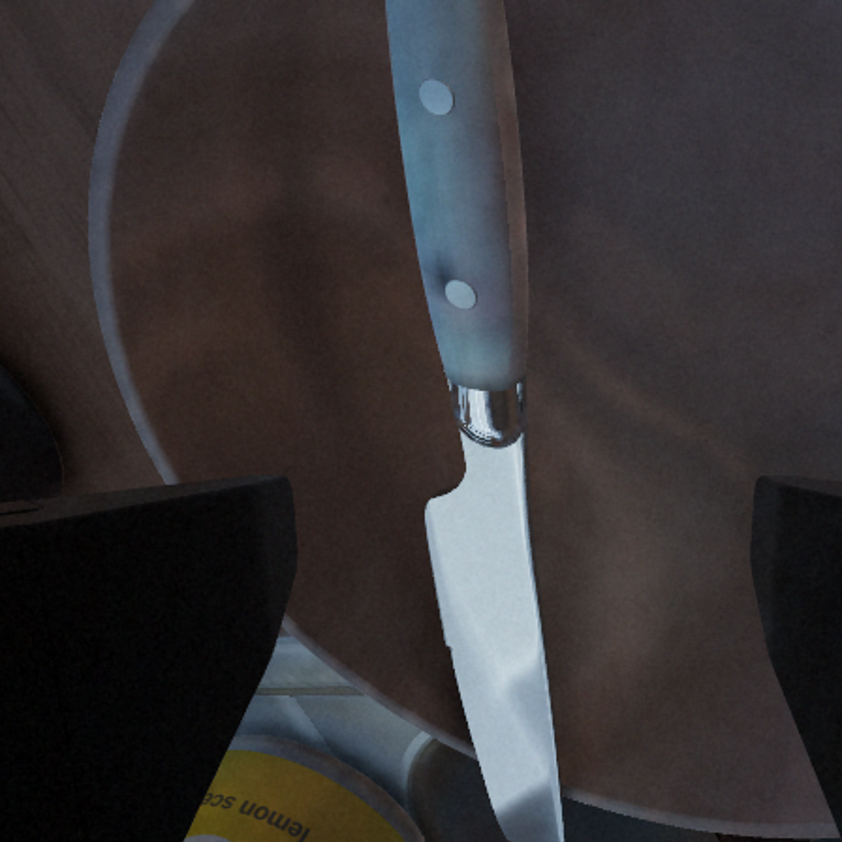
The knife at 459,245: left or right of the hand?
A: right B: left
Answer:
B
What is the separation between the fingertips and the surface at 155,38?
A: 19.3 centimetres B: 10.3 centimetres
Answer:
B
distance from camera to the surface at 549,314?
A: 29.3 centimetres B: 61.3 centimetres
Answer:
A
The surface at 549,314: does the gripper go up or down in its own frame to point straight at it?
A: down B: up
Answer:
A
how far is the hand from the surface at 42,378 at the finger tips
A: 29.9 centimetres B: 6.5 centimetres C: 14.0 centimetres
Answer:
A
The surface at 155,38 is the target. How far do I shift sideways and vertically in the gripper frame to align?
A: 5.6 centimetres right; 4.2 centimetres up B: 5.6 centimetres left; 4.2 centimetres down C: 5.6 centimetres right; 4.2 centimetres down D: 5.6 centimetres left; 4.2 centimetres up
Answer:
D
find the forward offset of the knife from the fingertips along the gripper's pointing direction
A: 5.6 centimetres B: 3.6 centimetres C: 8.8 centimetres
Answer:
A
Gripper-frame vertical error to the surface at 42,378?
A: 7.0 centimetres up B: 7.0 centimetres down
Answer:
B
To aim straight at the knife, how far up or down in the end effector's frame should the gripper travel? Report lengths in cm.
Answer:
1.5 centimetres up
